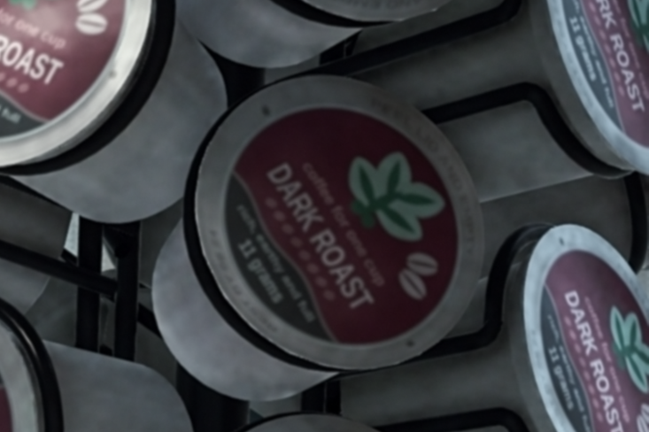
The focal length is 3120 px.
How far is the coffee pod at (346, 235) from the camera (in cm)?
51.1
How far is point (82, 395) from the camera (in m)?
0.526
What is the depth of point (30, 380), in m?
0.511
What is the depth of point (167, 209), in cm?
62.1
